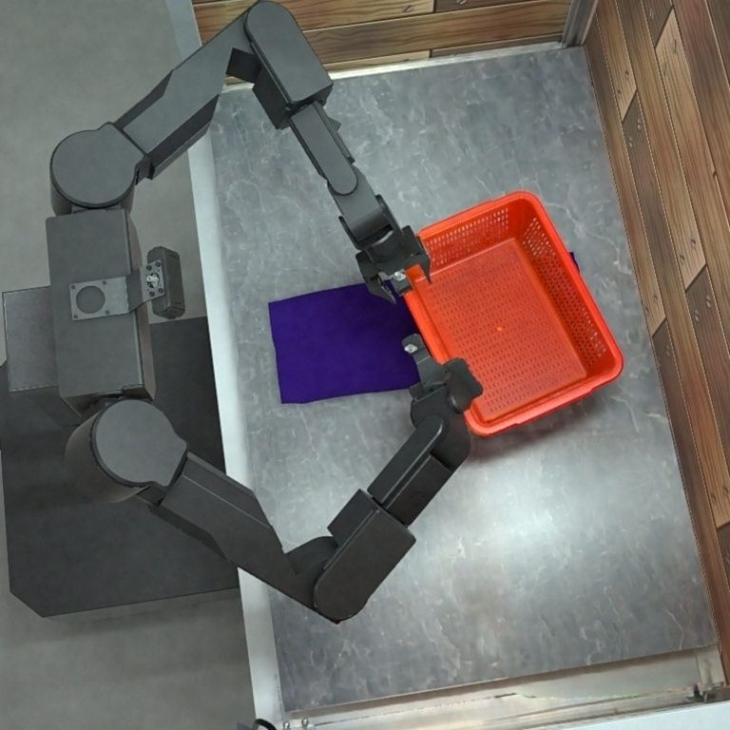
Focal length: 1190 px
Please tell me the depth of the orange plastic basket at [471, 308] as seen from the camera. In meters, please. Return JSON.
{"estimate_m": 2.04}

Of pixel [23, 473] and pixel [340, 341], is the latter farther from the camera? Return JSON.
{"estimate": false}

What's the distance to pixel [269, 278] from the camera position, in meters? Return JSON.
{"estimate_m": 2.14}

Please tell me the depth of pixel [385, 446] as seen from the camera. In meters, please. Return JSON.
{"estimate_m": 2.06}

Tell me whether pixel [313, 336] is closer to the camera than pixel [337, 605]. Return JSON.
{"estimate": false}

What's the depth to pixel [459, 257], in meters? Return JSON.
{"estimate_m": 2.06}

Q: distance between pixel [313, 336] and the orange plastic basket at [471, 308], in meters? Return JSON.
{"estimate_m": 0.29}

